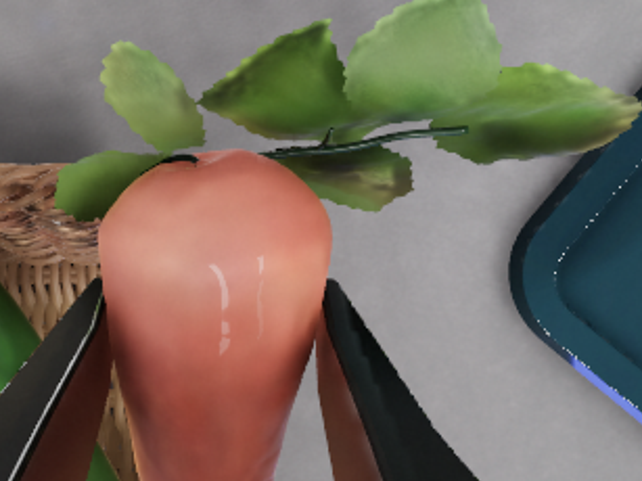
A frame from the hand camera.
Measured from the camera, the red carrot seen at (231,218) is 11 cm away.
Comparing how far pixel (258,321) and pixel (624,421) are from the camera, the farther is pixel (624,421).
The distance between the lens and pixel (528,49) is 25 cm.
The range from the camera to pixel (13,205) is 19 cm.
The distance between the camera and pixel (423,241) comes out to 26 cm.
